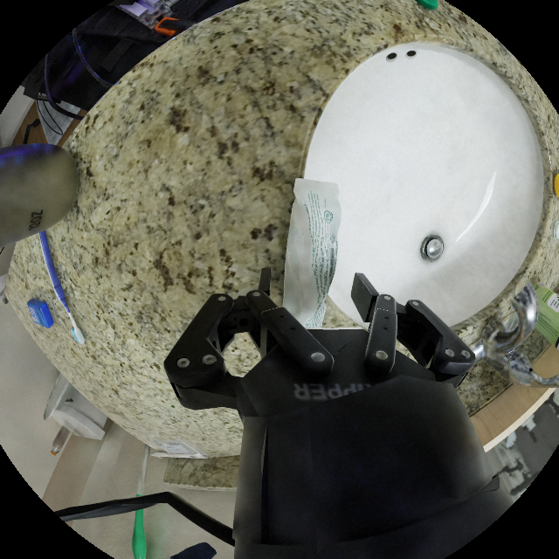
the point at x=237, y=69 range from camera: 11 cm
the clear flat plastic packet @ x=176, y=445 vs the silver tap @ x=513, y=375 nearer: The silver tap
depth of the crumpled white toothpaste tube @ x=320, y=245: 14 cm
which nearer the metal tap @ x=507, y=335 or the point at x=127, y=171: The point at x=127, y=171
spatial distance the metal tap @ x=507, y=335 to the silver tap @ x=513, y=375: 6 cm
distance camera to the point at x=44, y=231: 15 cm
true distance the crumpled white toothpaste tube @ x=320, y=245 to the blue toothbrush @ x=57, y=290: 31 cm
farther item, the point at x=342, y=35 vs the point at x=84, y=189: The point at x=84, y=189
